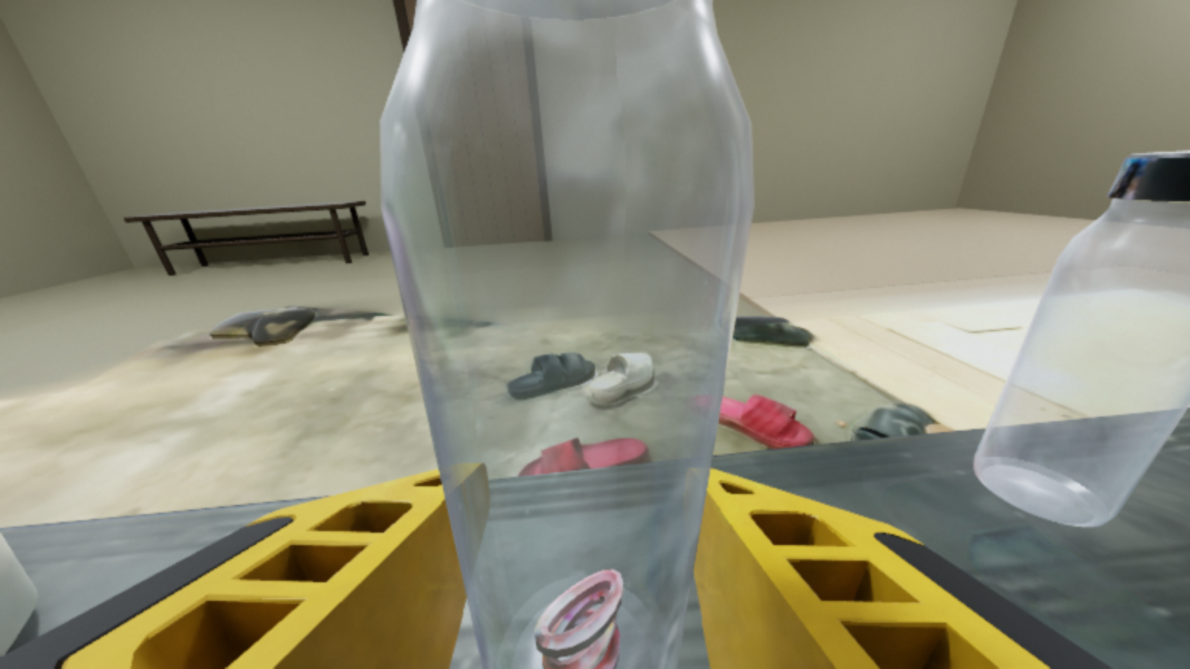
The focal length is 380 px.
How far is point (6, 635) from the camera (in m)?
0.14
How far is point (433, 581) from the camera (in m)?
0.06
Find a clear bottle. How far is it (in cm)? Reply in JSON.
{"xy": [1073, 406], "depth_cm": 14.8}
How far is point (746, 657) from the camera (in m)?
0.05
